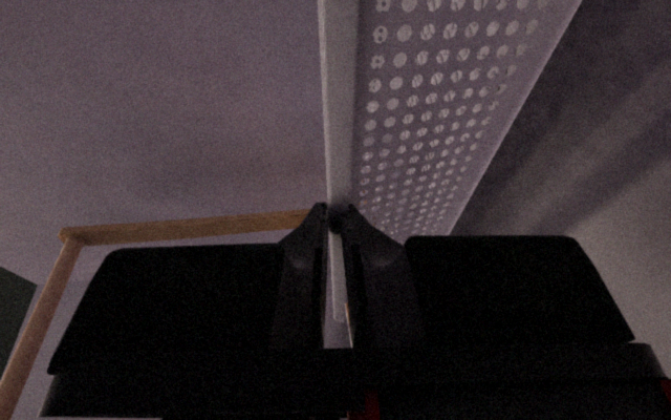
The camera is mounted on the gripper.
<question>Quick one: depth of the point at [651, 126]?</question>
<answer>about 4.9 in</answer>
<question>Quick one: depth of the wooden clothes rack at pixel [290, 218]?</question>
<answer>about 26.3 in</answer>
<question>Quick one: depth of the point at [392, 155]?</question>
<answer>about 5.4 in</answer>
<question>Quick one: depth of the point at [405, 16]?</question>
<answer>about 3.5 in</answer>
